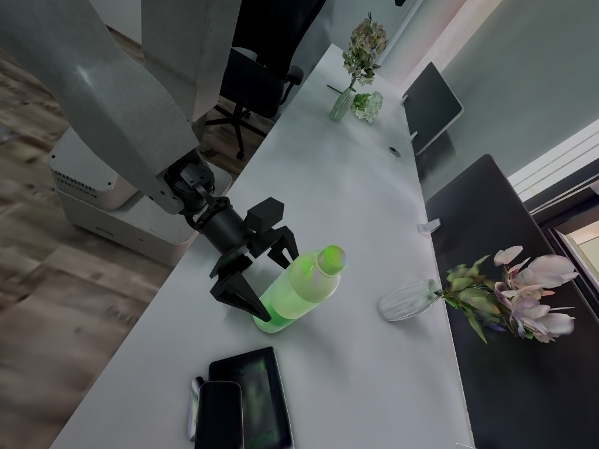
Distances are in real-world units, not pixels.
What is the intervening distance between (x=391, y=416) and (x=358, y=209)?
473 mm

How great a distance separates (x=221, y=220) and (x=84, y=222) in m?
0.97

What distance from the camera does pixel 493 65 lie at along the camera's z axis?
3.959 feet

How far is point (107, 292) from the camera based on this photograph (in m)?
0.96

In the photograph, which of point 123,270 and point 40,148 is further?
point 40,148

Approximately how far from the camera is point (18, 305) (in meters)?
0.83

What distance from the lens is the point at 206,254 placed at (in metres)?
0.43

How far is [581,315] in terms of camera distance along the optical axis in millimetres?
377

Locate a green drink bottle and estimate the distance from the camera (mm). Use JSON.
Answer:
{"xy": [307, 280], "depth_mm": 275}

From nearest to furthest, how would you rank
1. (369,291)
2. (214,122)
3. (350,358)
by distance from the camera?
(350,358) → (369,291) → (214,122)

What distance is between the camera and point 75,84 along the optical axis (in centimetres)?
25.5

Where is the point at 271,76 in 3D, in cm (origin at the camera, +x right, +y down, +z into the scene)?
(-18.5, -98.6, 164.1)

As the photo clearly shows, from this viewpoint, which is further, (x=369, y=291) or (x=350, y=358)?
(x=369, y=291)

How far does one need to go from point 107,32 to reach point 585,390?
75.6 centimetres

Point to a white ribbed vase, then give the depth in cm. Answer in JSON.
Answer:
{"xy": [400, 304], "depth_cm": 47.4}

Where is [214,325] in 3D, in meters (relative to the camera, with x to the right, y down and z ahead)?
(-0.127, 0.151, 0.370)

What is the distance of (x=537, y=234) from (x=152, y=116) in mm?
692

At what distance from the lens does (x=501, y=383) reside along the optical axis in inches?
16.91

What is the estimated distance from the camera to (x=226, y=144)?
1.77 meters

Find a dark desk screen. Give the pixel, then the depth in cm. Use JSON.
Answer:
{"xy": [436, 116], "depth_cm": 111.9}
